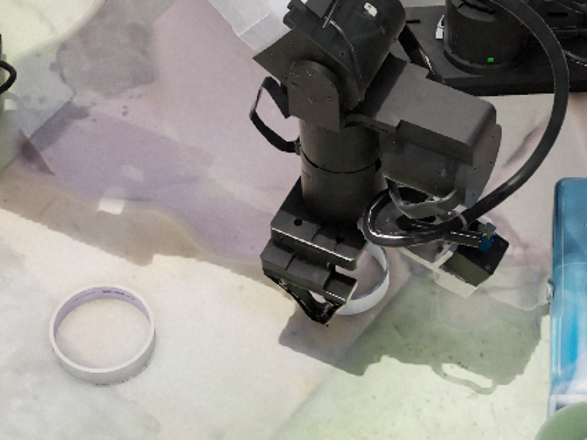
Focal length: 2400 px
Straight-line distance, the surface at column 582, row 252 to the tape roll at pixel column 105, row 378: thirty-four centimetres.
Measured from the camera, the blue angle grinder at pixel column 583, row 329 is one hundred sixty centimetres away.
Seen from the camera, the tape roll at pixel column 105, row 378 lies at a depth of one hundred sixty-five centimetres.
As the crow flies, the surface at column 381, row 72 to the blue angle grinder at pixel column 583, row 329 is twenty-four centimetres.
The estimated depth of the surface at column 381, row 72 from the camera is one hundred fifty centimetres.
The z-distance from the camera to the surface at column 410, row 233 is one hundred fifty-five centimetres.
